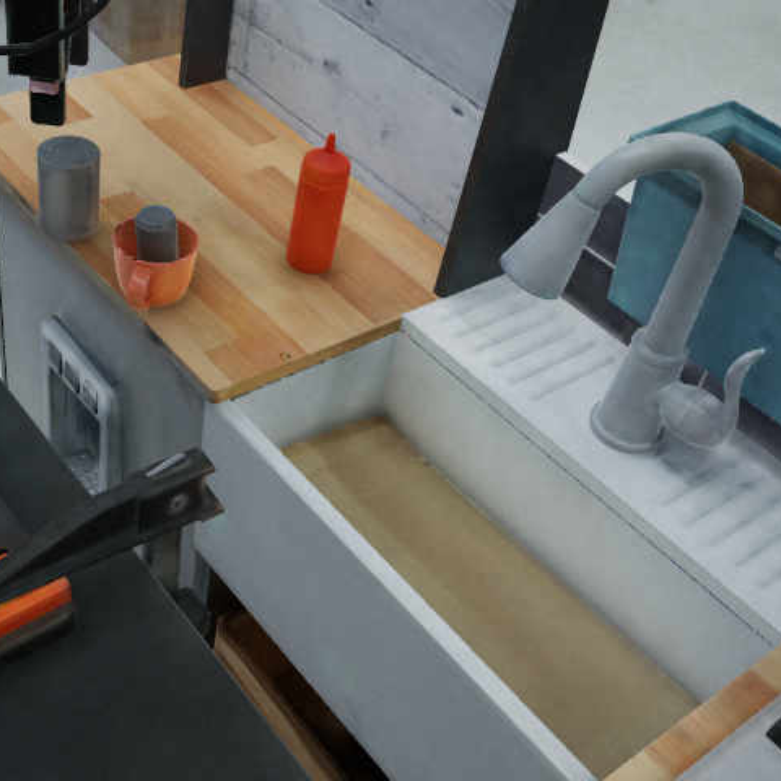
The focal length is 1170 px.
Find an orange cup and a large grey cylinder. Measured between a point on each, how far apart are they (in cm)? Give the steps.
Orange cup: at (178, 274), depth ≈ 78.4 cm
Large grey cylinder: at (69, 186), depth ≈ 81.7 cm
Offset across the image ≈ 10.2 cm
Depth offset = 81.7 - 78.4 = 3.3 cm
Straight-line distance = √(offset across the image² + depth offset²) = √(10.2² + 3.3²) = 10.7 cm
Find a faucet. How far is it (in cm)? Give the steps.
Pixel: (637, 389)
Opposite edges: (614, 376), (684, 415)
Span in the image = √((684 - 614)² + (415 - 376)²) = 80 px
Real span ≈ 5.1 cm
Depth = focal length × real span / span in the image = 1170 × 5.1 / 80 = 74.6 cm
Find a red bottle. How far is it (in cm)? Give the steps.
Pixel: (313, 235)
Opposite edges: (294, 198), (343, 208)
Span in the image = √((343 - 294)² + (208 - 198)²) = 50 px
Real span ≈ 3.4 cm
Depth = focal length × real span / span in the image = 1170 × 3.4 / 50 = 79.6 cm
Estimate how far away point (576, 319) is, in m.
0.845
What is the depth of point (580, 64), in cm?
77.3
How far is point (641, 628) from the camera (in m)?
0.739
